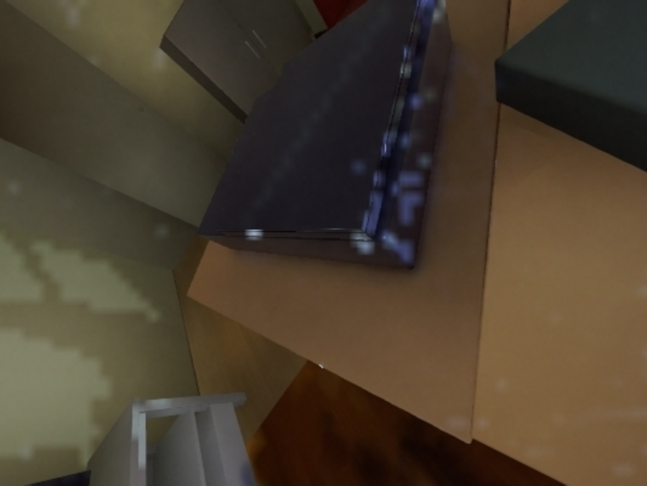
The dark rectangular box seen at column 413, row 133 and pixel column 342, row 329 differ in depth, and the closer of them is the dark rectangular box seen at column 413, row 133.
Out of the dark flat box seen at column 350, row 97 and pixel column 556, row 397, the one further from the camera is the dark flat box seen at column 350, row 97.
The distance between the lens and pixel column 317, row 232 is 22 centimetres.
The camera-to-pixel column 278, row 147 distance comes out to 32 centimetres.
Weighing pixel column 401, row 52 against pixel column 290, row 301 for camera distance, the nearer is pixel column 401, row 52.
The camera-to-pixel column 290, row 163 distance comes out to 28 centimetres.
